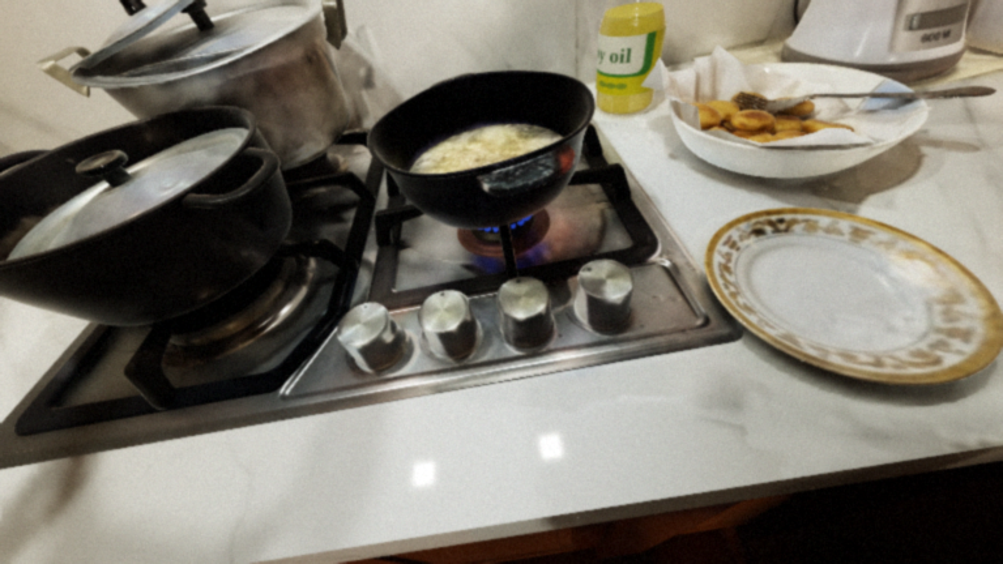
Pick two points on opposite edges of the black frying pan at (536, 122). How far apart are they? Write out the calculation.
Physical size ≈ 15.0 cm
Opposite edges: (373, 159), (582, 142)
Apparent size = √((582 − 373)² + (159 − 142)²) = 210 px
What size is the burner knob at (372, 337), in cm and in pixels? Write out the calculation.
Physical size ≈ 5.2 cm
Opposite edges: (351, 309), (394, 365)
Apparent size = √((394 − 351)² + (365 − 309)²) = 71 px
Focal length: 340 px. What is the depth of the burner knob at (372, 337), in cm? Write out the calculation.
Distance = focal length × physical size / apparent size = 340 × 5.2 / 71 = 24.9 cm
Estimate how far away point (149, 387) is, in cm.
24.8
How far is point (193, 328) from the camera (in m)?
0.285
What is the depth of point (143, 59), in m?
0.343
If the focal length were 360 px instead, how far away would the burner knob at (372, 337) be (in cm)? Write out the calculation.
Distance = focal length × physical size / apparent size = 360 × 5.2 / 71 = 26.4 cm
